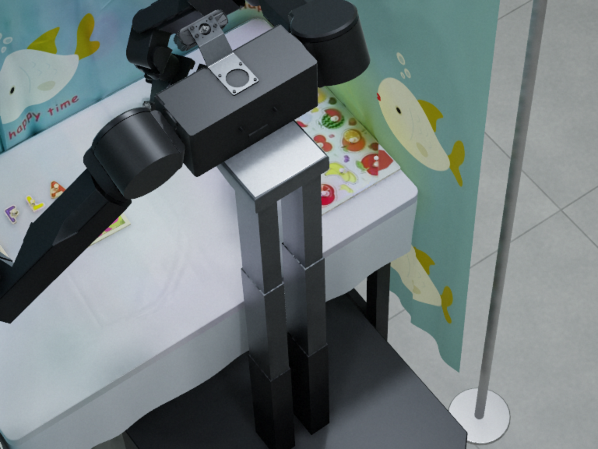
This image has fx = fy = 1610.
Question: Quick sanity check: the wooden fruit peg board located at (362, 185) more than 2 m out from the camera?
Answer: Yes.

Question: Estimate the camera's range to the spot at pixel (16, 360).
Answer: 3.12 m.

Question: Which one is more distant from the lens: the spot at pixel (543, 132) or the spot at pixel (86, 274)?
Answer: The spot at pixel (543, 132).

Question: Do you think the spot at pixel (589, 358) or the spot at pixel (26, 277) is closer to the camera?
Answer: The spot at pixel (26, 277).

Question: If I drew a straight line from the wooden fruit peg board located at (362, 185) to the spot at pixel (26, 277), how long would it be?
Answer: 0.84 m.

Question: i need the depth for the spot at pixel (199, 361)
Answer: 3.25 m.

Question: Would the spot at pixel (240, 312) be more than 2.5 m from the camera in this shot?
Answer: Yes.

